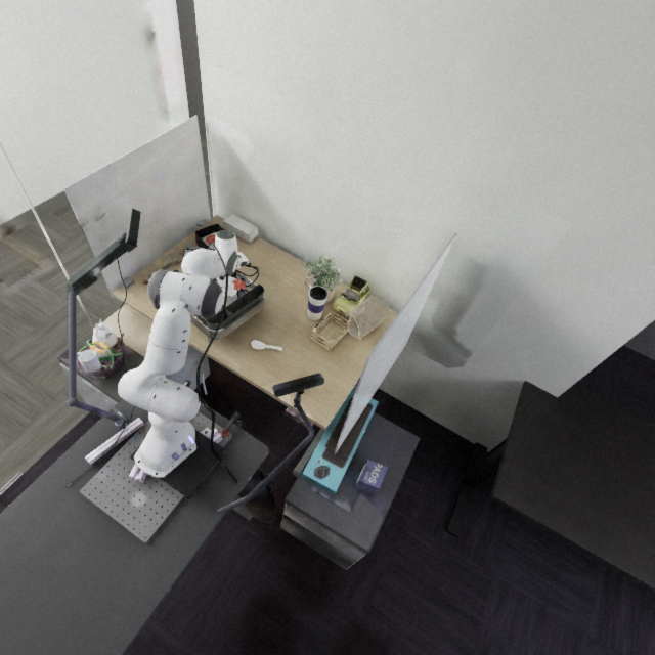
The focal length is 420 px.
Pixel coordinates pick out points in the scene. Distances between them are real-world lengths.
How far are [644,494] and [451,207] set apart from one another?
4.752 feet

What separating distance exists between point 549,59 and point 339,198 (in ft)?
3.014

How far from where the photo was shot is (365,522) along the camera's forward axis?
1702 millimetres

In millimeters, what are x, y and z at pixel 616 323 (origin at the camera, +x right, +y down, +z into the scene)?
(1100, -14, 1604)

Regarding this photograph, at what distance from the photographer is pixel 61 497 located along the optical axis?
1.456m

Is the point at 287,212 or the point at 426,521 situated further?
the point at 426,521

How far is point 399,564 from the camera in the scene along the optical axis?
2.141m

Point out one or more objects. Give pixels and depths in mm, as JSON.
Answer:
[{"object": "white power strip", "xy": [246, 231], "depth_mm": 2232}, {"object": "violet box", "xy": [374, 470], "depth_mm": 1738}, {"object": "green potted plant", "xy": [321, 281], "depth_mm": 1958}, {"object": "container", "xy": [92, 343], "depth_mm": 1861}]

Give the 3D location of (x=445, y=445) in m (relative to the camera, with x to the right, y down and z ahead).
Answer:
(0.719, 0.719, 2.566)

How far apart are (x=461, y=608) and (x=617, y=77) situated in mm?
2253

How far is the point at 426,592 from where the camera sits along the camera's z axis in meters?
2.085

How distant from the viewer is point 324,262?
2031 mm

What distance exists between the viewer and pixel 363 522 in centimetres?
170.1

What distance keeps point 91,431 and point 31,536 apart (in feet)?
1.226

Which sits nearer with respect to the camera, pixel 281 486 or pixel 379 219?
pixel 379 219

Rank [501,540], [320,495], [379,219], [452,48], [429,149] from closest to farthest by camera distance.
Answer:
1. [452,48]
2. [429,149]
3. [320,495]
4. [379,219]
5. [501,540]

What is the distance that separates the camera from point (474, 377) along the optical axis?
220.4 centimetres

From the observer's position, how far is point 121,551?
138.9 centimetres
